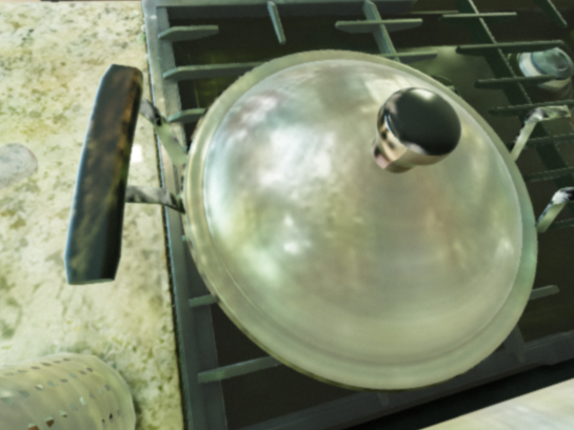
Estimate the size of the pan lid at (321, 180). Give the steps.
Real size ≈ 26.8 cm
Edge pixels: (228, 87), (492, 351)
Apparent size = sqrt((492 - 228)^2 + (351 - 87)^2) = 373 px
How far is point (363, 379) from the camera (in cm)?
17.2
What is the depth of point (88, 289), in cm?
26.2
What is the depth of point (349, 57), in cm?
26.4
